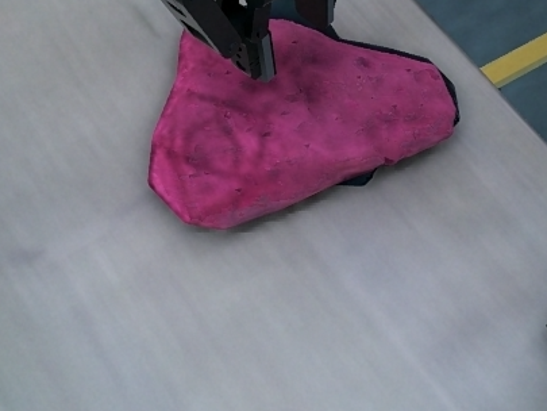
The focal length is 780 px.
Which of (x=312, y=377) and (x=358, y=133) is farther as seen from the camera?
(x=358, y=133)

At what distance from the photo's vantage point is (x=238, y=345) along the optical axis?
41.7 centimetres

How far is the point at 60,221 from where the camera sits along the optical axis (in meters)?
0.450

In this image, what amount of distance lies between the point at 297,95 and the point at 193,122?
61 millimetres

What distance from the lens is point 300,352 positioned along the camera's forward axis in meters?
0.415

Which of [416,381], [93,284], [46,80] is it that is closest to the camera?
[416,381]

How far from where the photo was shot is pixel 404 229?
44.3 cm

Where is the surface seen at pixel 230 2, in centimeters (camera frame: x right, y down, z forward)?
(-2.0, -9.6, 37.0)

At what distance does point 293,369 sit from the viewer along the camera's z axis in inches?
16.17

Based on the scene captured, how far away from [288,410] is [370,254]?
9.7cm

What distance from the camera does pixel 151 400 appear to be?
0.406m

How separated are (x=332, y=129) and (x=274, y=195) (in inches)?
2.06

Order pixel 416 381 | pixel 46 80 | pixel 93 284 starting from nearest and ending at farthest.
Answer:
pixel 416 381 < pixel 93 284 < pixel 46 80

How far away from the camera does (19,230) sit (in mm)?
448

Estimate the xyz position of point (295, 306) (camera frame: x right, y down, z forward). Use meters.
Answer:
(0.012, 0.055, 0.425)

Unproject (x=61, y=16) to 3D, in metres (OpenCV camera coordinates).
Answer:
(-0.135, -0.121, 0.511)

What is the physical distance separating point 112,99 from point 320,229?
152 millimetres

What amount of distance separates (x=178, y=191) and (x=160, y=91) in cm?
8.5

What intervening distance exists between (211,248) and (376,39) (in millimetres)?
175

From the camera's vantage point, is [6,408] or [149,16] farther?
[149,16]

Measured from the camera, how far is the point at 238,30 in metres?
0.362

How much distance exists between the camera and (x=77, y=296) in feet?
1.413
